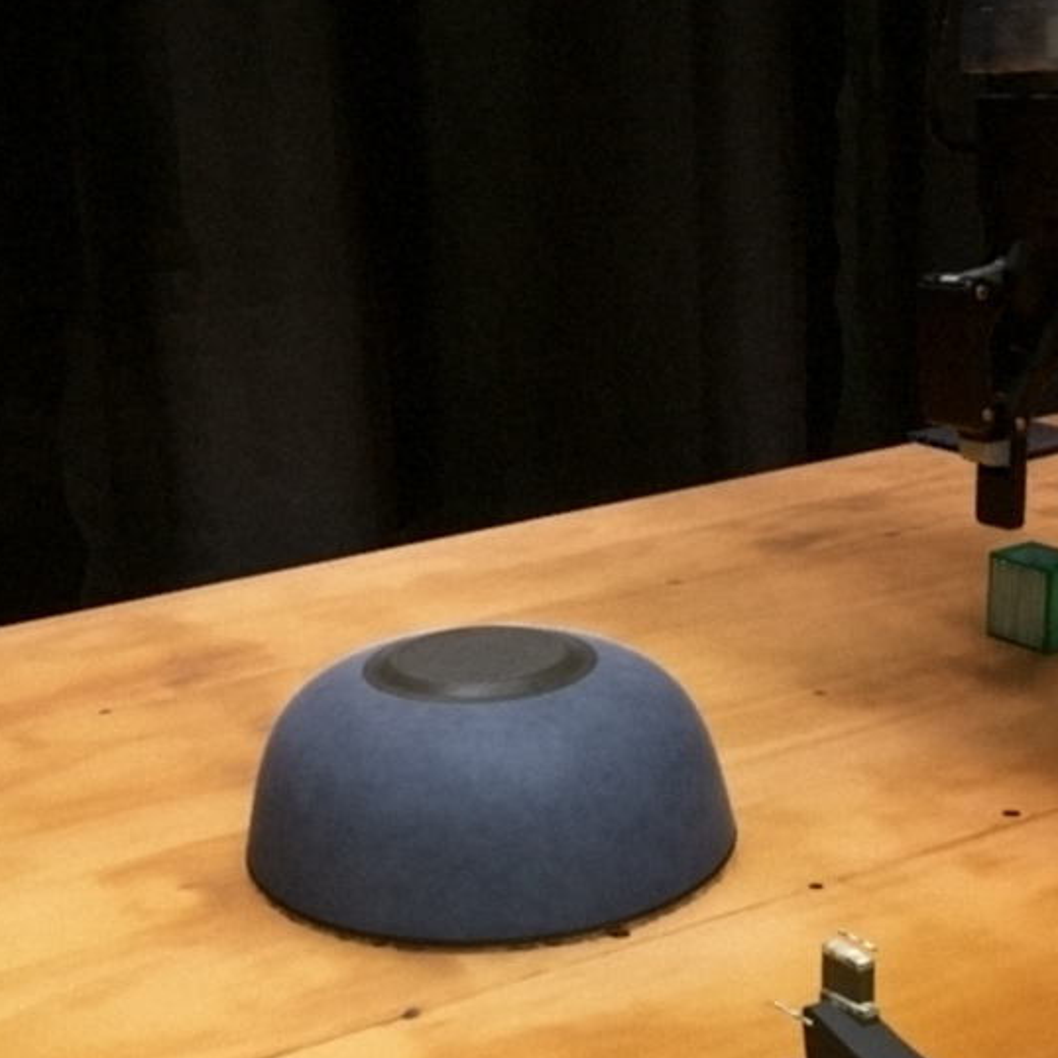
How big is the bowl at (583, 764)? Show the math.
Real span ≈ 15.4 cm
Opposite edges: (255, 785), (725, 785)
Span in pixels = 725 - 255 = 470 px
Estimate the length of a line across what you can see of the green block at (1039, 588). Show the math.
Real span ≈ 4.7 cm
Opposite edges: (1036, 652), (1042, 545)
Span in pixels = √((1042 - 1036)² + (652 - 545)²) = 107 px
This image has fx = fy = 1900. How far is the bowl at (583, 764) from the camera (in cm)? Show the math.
Depth = focal length × real span / span in pixels = 1900 × 15.4 / 470 = 62.3 cm
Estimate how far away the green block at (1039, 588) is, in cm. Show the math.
Depth = focal length × real span / span in pixels = 1900 × 4.7 / 107 = 83.5 cm
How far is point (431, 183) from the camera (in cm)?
105.9
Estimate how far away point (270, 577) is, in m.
0.99
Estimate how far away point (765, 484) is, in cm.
110.4
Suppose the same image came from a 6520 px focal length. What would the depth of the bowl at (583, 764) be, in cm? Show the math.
Depth = focal length × real span / span in pixels = 6520 × 15.4 / 470 = 213.6 cm
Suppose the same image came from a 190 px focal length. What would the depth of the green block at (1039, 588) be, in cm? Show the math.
Depth = focal length × real span / span in pixels = 190 × 4.7 / 107 = 8.3 cm
